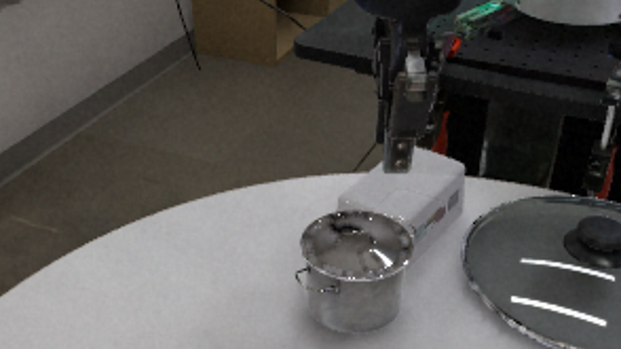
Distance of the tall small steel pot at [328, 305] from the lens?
61.0 centimeters.
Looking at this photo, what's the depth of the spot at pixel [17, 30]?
208.7 centimeters.
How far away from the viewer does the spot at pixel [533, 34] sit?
92.7 centimeters.
